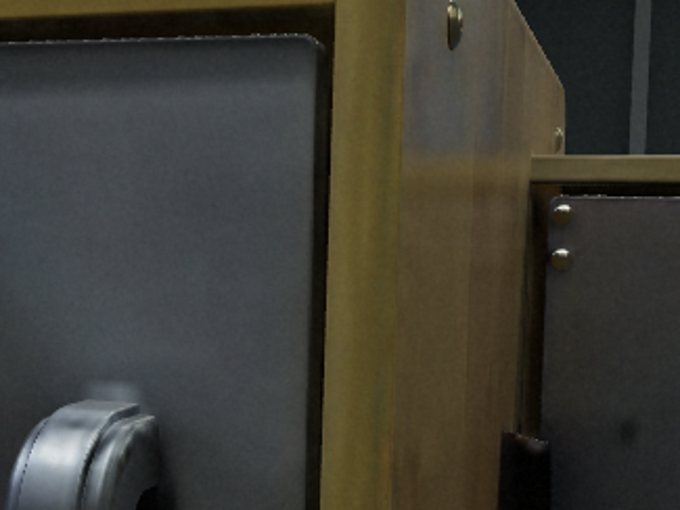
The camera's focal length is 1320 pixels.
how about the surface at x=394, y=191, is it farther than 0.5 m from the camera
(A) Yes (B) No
(B) No
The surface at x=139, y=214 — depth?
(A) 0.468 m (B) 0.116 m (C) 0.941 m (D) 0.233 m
(D) 0.233 m
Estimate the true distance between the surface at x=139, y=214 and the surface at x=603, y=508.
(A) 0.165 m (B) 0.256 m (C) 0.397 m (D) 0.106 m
(B) 0.256 m
